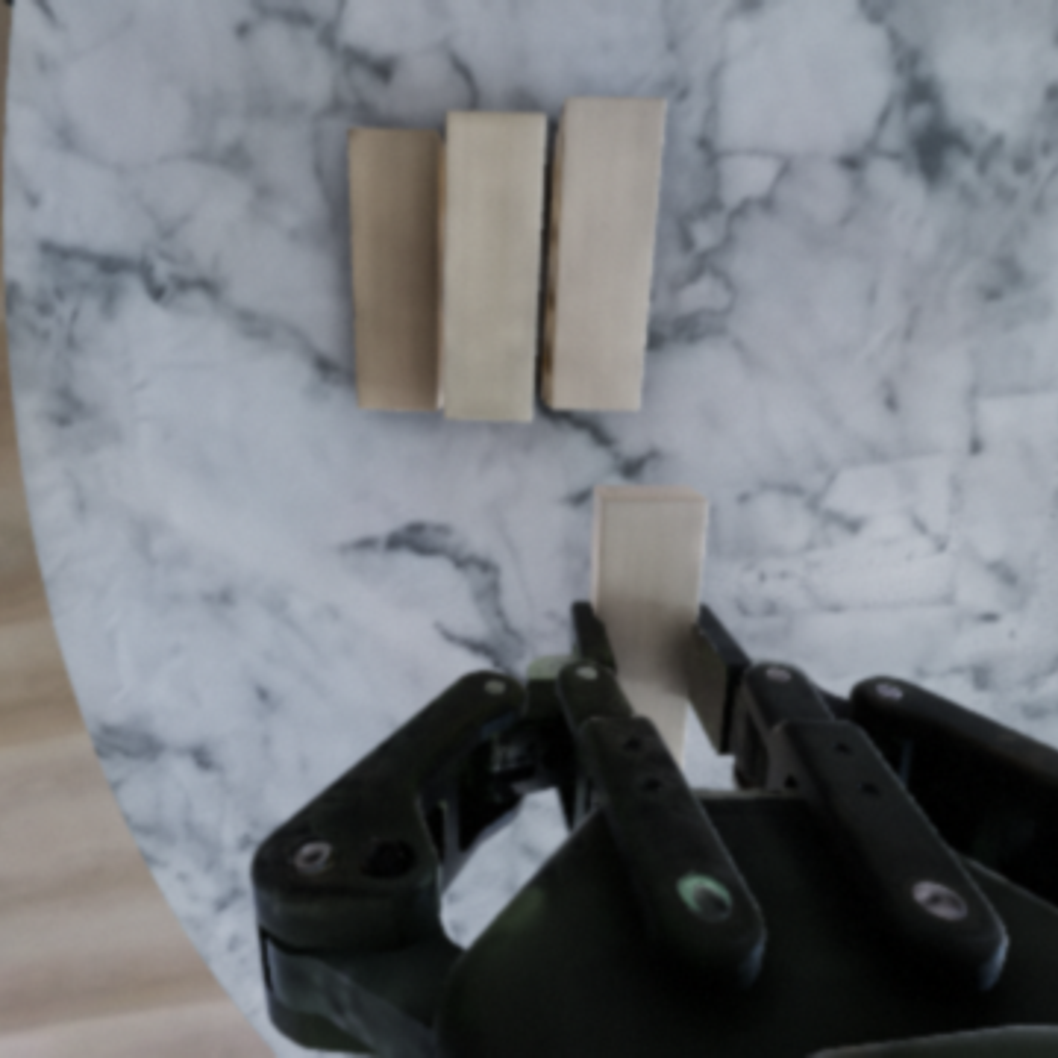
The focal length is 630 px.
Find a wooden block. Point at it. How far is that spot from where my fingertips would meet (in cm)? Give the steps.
Where the fingertips would meet: at (635, 635), depth ≈ 16.9 cm
Wooden block: at (601, 265), depth ≈ 16.2 cm
Ahead = object depth − fingertip depth = 16.2 − 16.9 = -0.7 cm
Right of the fingertips ≈ -1.0 cm
Down from the fingertips ≈ -9.7 cm
Total distance = √(ahead² + right² + down²) = √((-0.7)² + (-1.0)² + (-9.7)²) = 9.8 cm
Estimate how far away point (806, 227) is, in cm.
18.8
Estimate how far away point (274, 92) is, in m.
0.179
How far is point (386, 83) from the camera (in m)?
0.178
